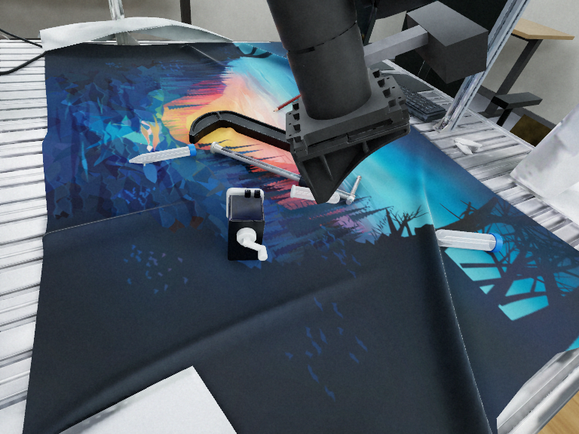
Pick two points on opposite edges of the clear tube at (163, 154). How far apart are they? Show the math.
Real size ≈ 10.1 cm
Edge pixels: (129, 161), (189, 150)
Size in pixels = √((189 − 129)² + (161 − 150)²) = 61 px
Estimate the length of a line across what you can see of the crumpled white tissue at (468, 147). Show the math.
Real size ≈ 5.4 cm
Edge pixels: (455, 143), (477, 150)
Size in pixels = √((477 − 455)² + (150 − 143)²) = 23 px
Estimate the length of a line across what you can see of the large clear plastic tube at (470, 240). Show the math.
Real size ≈ 9.8 cm
Edge pixels: (436, 237), (496, 243)
Size in pixels = √((496 − 436)² + (243 − 237)²) = 60 px
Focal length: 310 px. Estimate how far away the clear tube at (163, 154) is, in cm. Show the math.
Depth = focal length × real size ÷ size in pixels = 310 × 10.1 ÷ 61 = 51.3 cm
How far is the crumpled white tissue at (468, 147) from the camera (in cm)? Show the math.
Depth = focal length × real size ÷ size in pixels = 310 × 5.4 ÷ 23 = 72.8 cm
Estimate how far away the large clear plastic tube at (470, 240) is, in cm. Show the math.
Depth = focal length × real size ÷ size in pixels = 310 × 9.8 ÷ 60 = 50.6 cm
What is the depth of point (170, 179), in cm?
52.3
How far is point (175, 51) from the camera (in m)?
0.919
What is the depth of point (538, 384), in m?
0.374
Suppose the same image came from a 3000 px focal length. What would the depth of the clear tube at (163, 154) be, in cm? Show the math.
Depth = focal length × real size ÷ size in pixels = 3000 × 10.1 ÷ 61 = 496.7 cm
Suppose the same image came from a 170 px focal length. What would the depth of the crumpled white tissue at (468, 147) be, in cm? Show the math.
Depth = focal length × real size ÷ size in pixels = 170 × 5.4 ÷ 23 = 39.9 cm
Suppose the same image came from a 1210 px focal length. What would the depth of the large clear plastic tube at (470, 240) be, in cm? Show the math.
Depth = focal length × real size ÷ size in pixels = 1210 × 9.8 ÷ 60 = 197.6 cm
